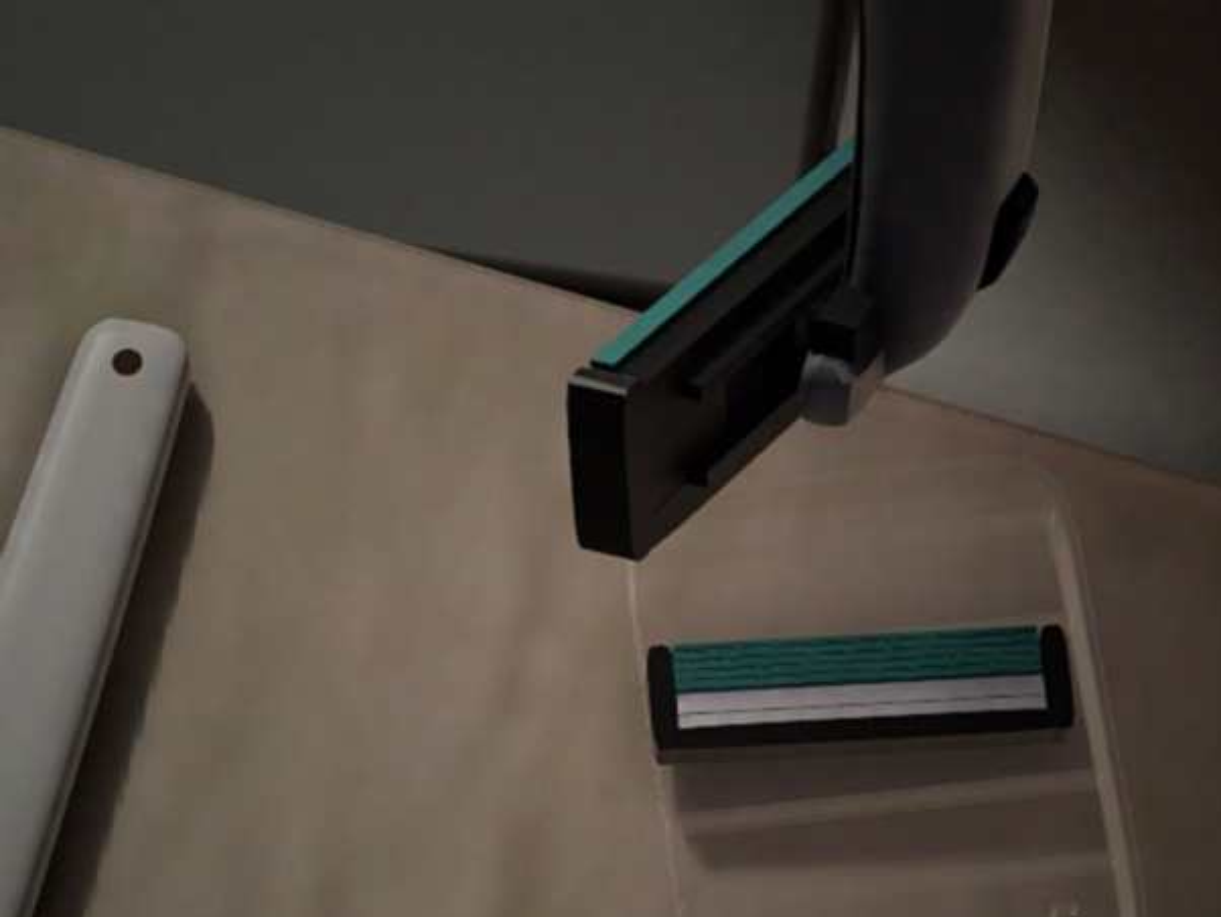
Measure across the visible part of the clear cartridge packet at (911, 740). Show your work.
Actual size ≈ 4.5 cm
Edge pixels: (647, 780), (1111, 711)
Apparent size = √((1111 - 647)² + (780 - 711)²) = 469 px
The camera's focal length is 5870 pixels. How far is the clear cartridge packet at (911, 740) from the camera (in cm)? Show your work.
Distance = focal length · actual size / apparent size = 5870 · 4.5 / 469 = 56.3 cm
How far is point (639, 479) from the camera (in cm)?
32.0
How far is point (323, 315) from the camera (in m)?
0.578
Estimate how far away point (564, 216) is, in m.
1.046
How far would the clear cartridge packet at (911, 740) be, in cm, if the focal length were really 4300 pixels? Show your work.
Distance = focal length · actual size / apparent size = 4300 · 4.5 / 469 = 41.3 cm
